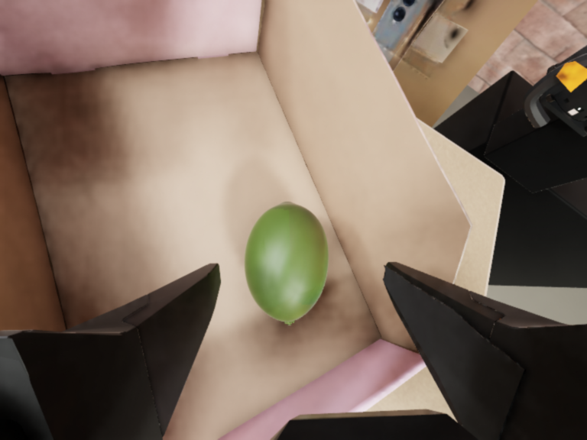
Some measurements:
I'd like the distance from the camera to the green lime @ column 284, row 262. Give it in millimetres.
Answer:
The green lime @ column 284, row 262 sits about 132 mm away.
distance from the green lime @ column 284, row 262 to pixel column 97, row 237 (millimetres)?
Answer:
Approximately 136 mm.
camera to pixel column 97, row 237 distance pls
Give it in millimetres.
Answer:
About 162 mm.
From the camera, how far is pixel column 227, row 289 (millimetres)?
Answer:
That's 175 mm.
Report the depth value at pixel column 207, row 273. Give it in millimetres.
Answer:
Depth: 90 mm.
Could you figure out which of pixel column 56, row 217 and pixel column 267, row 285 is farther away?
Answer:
Pixel column 56, row 217 lies farther out.
